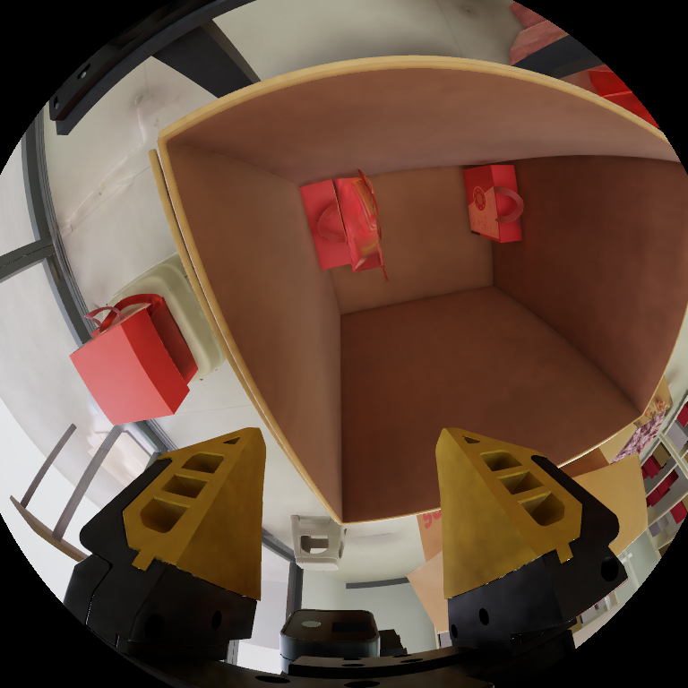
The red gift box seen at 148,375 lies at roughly 10.6 in from the camera.
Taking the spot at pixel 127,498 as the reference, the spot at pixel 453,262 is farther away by 22.0 in.
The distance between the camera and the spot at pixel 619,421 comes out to 7.9 in.
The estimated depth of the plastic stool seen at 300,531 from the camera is 47.8 in.
